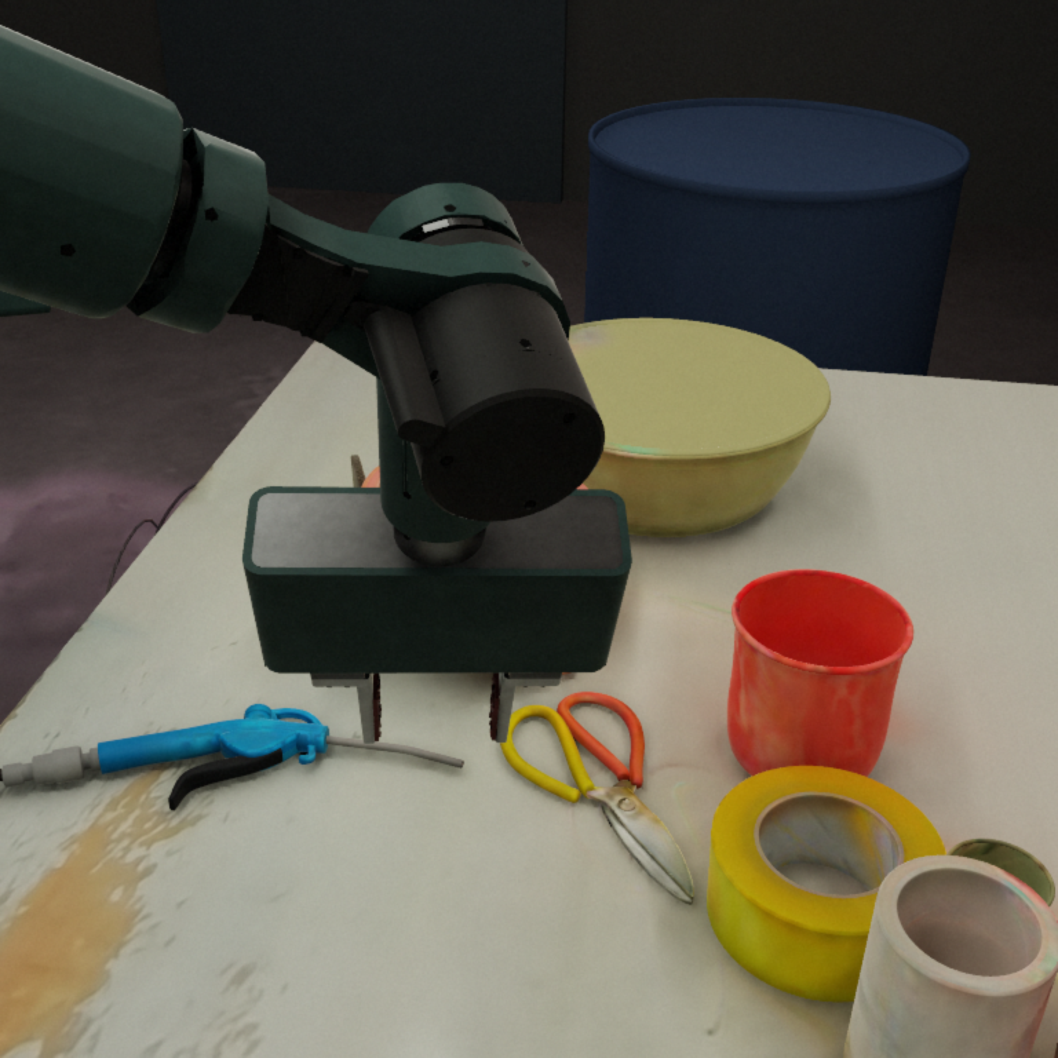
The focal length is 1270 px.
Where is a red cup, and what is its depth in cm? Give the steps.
Position in the image: (835, 704)
Edge pixels: (731, 669), (897, 677)
Size in pixels = √((897 - 731)² + (677 - 669)²) = 166 px
Real size ≈ 10.7 cm
Distance = focal length × real size / size in pixels = 1270 × 10.7 / 166 = 81.9 cm
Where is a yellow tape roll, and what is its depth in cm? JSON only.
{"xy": [774, 919], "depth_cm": 69.2}
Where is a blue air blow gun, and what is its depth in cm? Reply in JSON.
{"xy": [261, 740], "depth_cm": 86.8}
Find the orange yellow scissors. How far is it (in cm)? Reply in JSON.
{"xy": [628, 809], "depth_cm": 82.9}
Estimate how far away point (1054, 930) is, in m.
0.606
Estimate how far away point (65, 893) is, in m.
0.773
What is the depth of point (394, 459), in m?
0.456
